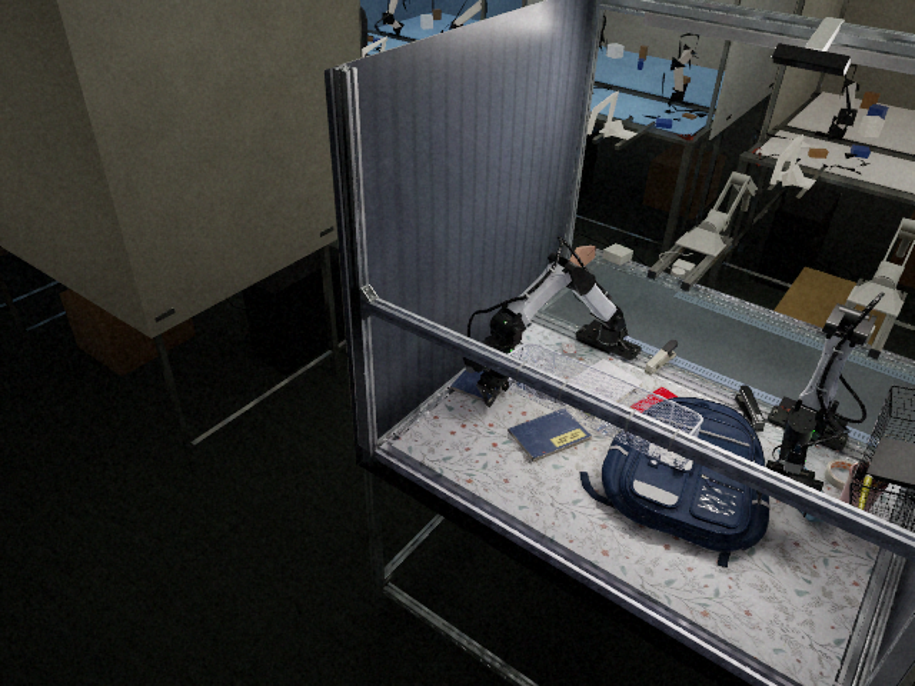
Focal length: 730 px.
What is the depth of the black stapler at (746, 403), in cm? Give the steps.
Physical size ≈ 13.4 cm
Opposite edges: (739, 388), (761, 431)
Apparent size = sqrt((761 - 739)^2 + (431 - 388)^2) = 48 px
Depth = focal length * physical size / apparent size = 730 * 13.4 / 48 = 203.8 cm
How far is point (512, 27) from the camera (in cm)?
176.2
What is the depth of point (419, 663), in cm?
222.3
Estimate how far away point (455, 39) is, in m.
1.601
